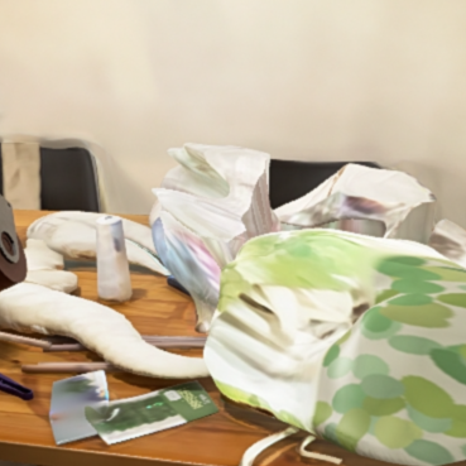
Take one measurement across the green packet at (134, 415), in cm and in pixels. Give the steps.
True size ≈ 13.6 cm
Opposite edges: (92, 426), (210, 398)
Apparent size = √((210 - 92)² + (426 - 398)²) = 121 px
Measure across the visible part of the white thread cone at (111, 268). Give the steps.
True size ≈ 12.4 cm
Opposite edges: (104, 216), (116, 304)
Apparent size = √((116 - 104)² + (304 - 216)²) = 89 px
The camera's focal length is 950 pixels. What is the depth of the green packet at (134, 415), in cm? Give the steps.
Distance = focal length · true size / apparent size = 950 · 13.6 / 121 = 106.8 cm
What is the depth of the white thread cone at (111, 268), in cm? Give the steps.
Distance = focal length · true size / apparent size = 950 · 12.4 / 89 = 132.4 cm
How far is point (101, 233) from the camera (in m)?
1.30
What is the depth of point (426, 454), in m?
0.89
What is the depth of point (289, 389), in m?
0.98
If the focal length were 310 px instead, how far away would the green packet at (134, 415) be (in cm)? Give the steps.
Distance = focal length · true size / apparent size = 310 · 13.6 / 121 = 34.8 cm
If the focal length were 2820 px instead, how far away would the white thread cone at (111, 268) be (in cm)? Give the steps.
Distance = focal length · true size / apparent size = 2820 · 12.4 / 89 = 392.9 cm
